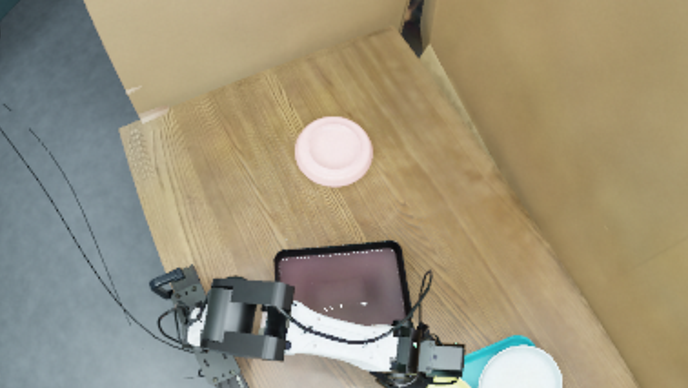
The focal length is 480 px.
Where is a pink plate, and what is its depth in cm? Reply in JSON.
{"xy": [324, 161], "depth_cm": 109.6}
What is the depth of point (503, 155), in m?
1.16
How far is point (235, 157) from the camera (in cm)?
109.7
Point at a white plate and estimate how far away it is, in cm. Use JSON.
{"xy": [506, 381], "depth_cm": 89.1}
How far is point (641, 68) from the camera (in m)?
0.67
